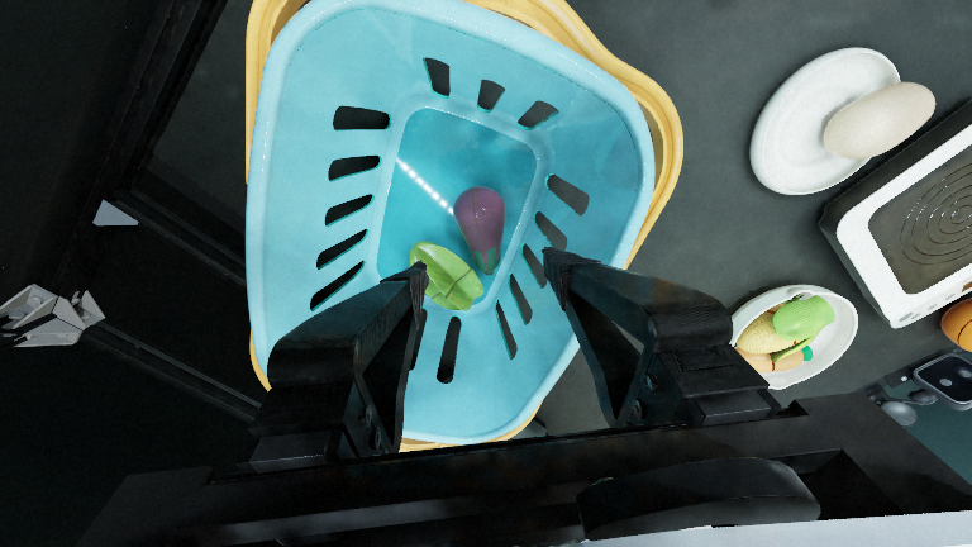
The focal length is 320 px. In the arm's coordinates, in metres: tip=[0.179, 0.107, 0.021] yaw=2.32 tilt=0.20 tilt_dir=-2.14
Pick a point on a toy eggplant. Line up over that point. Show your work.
Toy eggplant: pixel (476, 219)
Going straight down, the gripper lands at: (483, 208)
Gap right in the picture ≈ -0.005 m
Gap up in the picture ≈ -0.007 m
Picture right, in the arm's axes = (cos(yaw), sin(yaw)) = (cos(2.32), sin(2.32)) = (-0.681, 0.732)
Picture up, in the arm's axes = (-sin(yaw), cos(yaw)) = (-0.732, -0.681)
Move = gap right × picture right + gap up × picture up = -0.005 × (-0.681, 0.732) + (-0.007) × (-0.732, -0.681) = (0.009, 0.001) m
Target = tip + move = (0.179, 0.107) + (0.009, 0.001) = (0.188, 0.108) m
Distance to move = √(0.009² + 0.001²) = 0.009 m
Already lined up (within 0.02 m)? 0.009 < 0.02, so yes
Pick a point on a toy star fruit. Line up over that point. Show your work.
Toy star fruit: pixel (458, 291)
Going straight down, the gripper lands at: (483, 208)
Gap right in the picture ≈ -0.026 m
Gap up in the picture ≈ -0.073 m
Picture right, in the arm's axes = (cos(yaw), sin(yaw)) = (cos(2.32), sin(2.32)) = (-0.681, 0.732)
Picture up, in the arm's axes = (-sin(yaw), cos(yaw)) = (-0.732, -0.681)
Move = gap right × picture right + gap up × picture up = -0.026 × (-0.681, 0.732) + (-0.073) × (-0.732, -0.681) = (0.071, 0.031) m
Target = tip + move = (0.179, 0.107) + (0.071, 0.031) = (0.250, 0.138) m
Distance to move = √(0.071² + 0.031²) = 0.077 m
Already lined up (within 0.02 m)? 0.077 ≥ 0.02, so no
